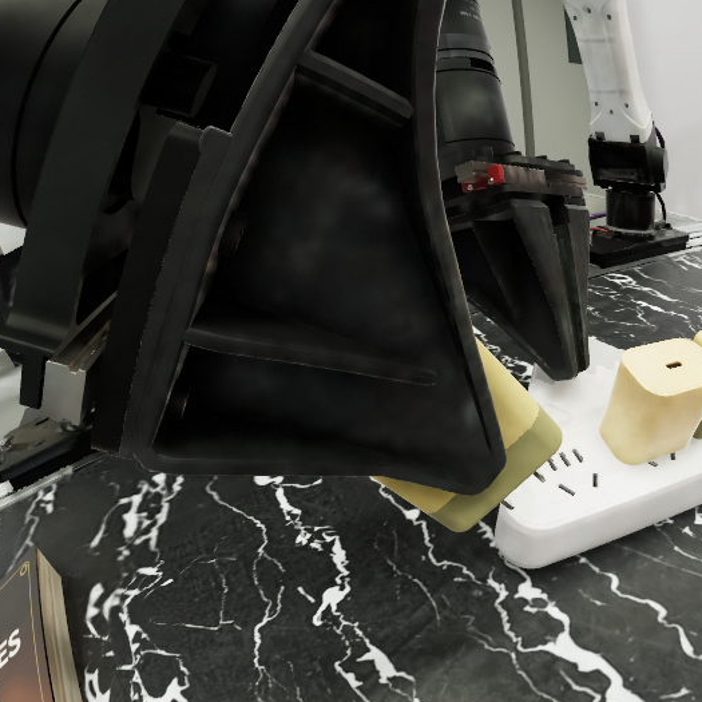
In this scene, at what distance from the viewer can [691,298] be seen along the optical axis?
0.40 meters

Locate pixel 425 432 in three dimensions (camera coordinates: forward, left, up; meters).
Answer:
(0.102, -0.016, -0.017)

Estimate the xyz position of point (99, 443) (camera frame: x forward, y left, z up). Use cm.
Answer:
(6.9, 3.9, -1.2)

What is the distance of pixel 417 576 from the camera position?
189 mm

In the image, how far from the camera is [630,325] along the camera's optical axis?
36.2 cm

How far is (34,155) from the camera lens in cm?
6.5

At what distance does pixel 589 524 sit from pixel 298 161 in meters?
0.16

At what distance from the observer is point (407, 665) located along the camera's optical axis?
15.3cm

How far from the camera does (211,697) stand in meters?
0.15

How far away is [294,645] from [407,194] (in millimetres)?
170

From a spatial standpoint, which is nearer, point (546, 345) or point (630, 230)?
point (546, 345)

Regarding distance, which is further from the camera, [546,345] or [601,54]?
[601,54]

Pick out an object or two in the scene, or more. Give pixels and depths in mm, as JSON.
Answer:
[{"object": "yellow-orange plug", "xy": [670, 399], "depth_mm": 152}]

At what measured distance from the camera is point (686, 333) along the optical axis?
33.8cm

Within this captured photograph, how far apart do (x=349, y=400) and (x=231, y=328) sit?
0.107 feet

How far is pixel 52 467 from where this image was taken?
340 millimetres

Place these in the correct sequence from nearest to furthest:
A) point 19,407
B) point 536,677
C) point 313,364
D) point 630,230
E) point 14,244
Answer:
point 313,364, point 536,677, point 14,244, point 19,407, point 630,230

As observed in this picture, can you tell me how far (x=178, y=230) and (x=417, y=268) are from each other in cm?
4.3
